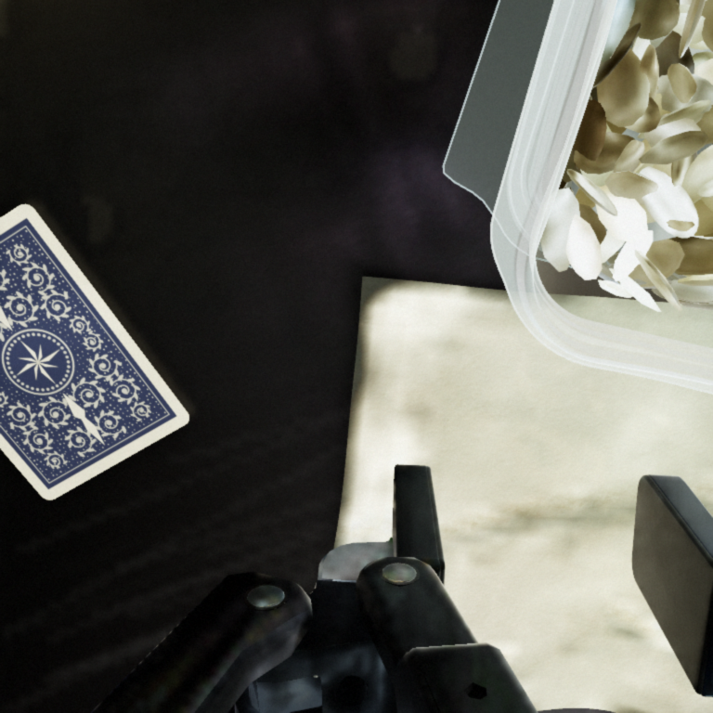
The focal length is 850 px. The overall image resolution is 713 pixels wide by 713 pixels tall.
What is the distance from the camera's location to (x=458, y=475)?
0.300m

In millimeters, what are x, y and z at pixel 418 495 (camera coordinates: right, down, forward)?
(11, 24, 148)

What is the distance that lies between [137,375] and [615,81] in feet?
0.563

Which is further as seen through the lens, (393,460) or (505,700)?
(393,460)

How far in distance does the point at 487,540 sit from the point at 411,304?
9.6 cm

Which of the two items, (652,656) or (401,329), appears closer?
(401,329)

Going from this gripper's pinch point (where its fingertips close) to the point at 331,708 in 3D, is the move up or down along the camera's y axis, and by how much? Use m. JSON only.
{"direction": "down", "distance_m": 0.018}

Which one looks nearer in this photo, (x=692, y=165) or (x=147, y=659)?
(x=147, y=659)

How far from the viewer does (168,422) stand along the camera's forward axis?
28.9 centimetres

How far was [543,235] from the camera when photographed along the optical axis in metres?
0.221

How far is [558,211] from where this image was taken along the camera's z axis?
21.9cm

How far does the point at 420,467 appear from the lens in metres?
0.159

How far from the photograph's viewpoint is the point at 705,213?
228 millimetres

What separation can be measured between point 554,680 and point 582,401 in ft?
0.396

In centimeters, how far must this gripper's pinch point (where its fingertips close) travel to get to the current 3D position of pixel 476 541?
15.0

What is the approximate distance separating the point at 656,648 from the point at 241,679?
270mm

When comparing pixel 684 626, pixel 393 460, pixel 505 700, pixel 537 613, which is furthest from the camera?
pixel 537 613

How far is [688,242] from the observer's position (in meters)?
0.227

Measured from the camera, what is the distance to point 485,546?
1.020ft

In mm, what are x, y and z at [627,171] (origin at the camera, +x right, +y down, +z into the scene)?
(69, -47, 215)

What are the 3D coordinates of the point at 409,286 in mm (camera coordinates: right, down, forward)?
(17, -22, 272)

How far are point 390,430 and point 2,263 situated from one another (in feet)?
0.450

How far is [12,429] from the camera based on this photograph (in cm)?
28.9

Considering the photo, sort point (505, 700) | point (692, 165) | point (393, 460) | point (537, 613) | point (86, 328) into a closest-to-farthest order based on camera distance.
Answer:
point (505, 700)
point (692, 165)
point (86, 328)
point (393, 460)
point (537, 613)

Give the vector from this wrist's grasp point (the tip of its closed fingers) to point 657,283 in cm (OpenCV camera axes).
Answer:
(4.3, -4.8, 5.3)

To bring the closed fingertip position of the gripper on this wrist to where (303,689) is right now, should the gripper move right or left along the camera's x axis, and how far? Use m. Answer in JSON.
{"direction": "left", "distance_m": 0.041}

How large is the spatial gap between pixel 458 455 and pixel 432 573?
178 mm
